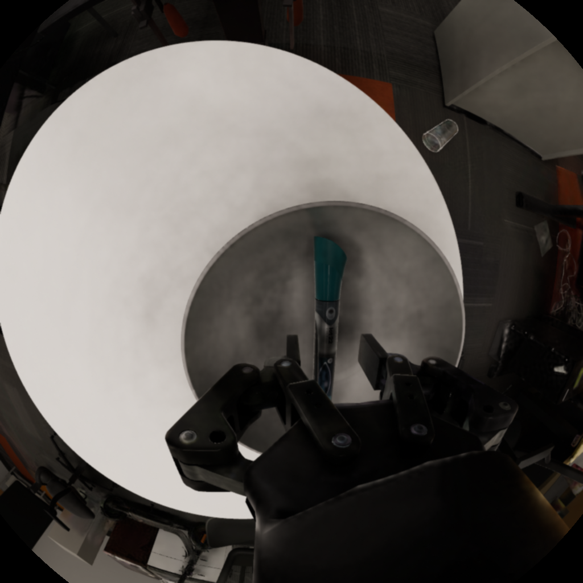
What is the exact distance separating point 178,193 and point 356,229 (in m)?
0.14

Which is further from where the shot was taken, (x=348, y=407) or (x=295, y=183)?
(x=295, y=183)

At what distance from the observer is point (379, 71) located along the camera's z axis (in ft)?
2.38

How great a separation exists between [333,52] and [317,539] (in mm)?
1250

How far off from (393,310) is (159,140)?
233 millimetres

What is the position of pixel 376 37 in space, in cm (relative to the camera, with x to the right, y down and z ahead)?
(38.2, -113.7, 67.5)

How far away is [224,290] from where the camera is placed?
0.16 meters

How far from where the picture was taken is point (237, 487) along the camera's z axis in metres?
0.06

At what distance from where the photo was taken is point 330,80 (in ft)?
0.50

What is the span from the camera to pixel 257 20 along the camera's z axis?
10.95 inches

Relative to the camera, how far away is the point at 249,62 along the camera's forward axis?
14.7 cm

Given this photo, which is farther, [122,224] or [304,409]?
[122,224]

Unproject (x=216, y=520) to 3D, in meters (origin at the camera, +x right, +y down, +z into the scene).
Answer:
(-0.340, 1.029, 0.771)

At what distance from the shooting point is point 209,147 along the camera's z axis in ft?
0.54

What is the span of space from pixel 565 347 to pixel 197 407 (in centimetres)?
135.1

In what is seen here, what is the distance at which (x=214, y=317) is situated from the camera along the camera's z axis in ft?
0.53

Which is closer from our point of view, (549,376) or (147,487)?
(147,487)
